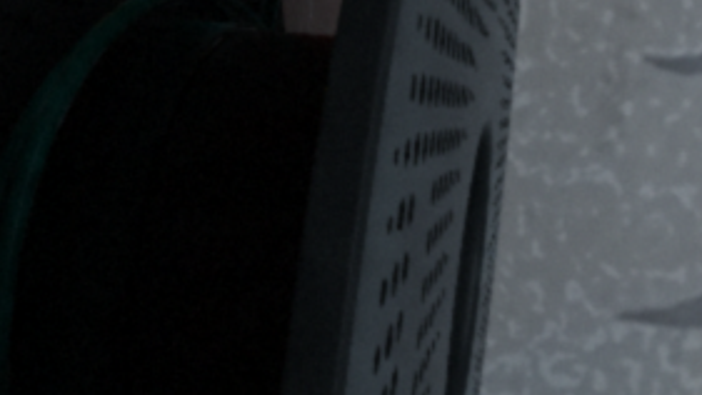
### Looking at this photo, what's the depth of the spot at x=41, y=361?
0.118m

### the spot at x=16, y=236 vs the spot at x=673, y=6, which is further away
the spot at x=673, y=6

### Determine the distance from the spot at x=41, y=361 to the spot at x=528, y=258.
0.338m

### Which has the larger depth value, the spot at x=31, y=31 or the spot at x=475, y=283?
the spot at x=475, y=283

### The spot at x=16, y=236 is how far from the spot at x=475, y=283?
0.095m

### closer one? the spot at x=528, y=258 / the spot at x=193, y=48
the spot at x=193, y=48

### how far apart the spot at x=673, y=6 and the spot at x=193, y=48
0.329m

